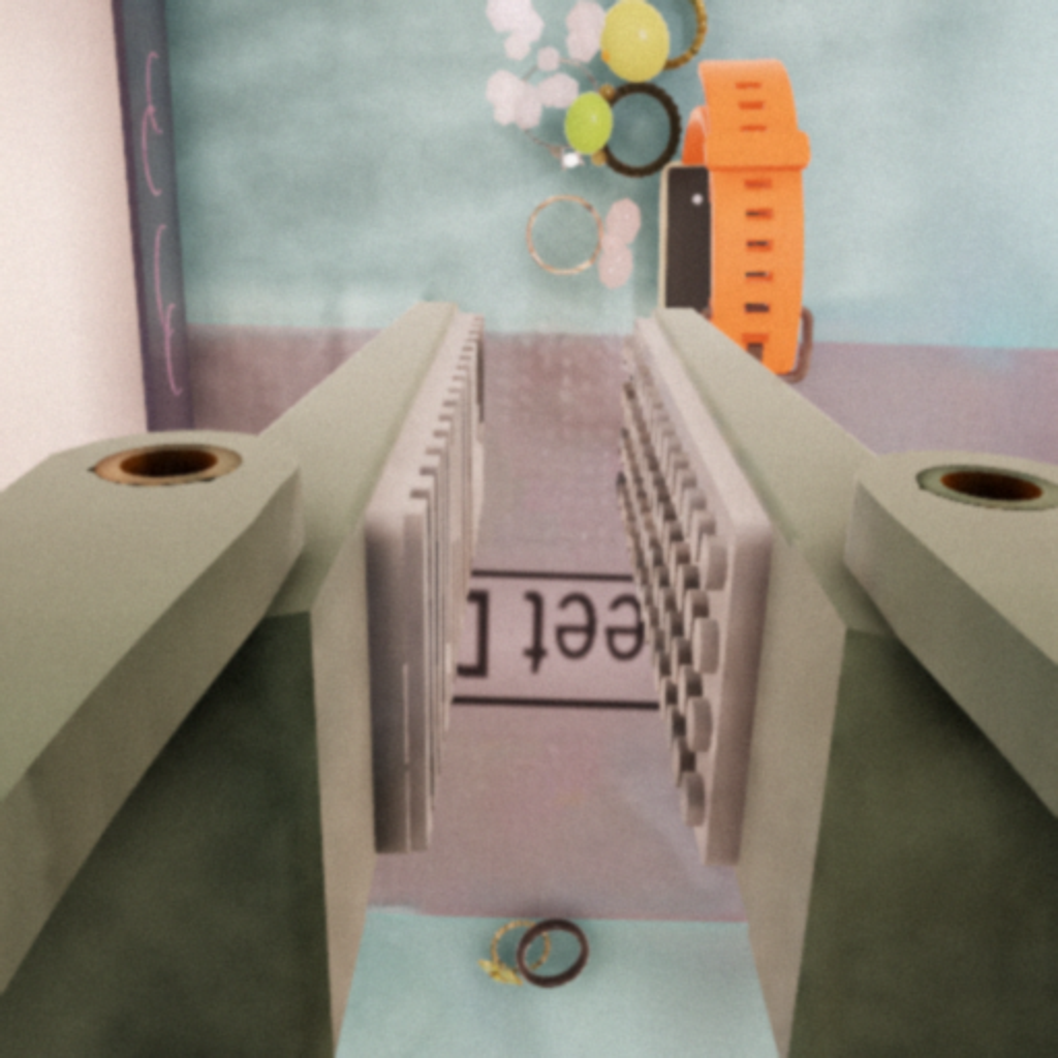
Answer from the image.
Of the orange smartwatch and the pink ring at x=612, y=257, the lower depth value goes to the orange smartwatch.
In the depth comparison of the yellow jewelry at x=645, y=46 and the dark brown ring at x=548, y=980, the closer one is the yellow jewelry.
In reality, the dark brown ring at x=548, y=980 is 2.2 centimeters wide.
The depth of the pale pink bead bracelet at x=517, y=102 is 24.0 centimeters.
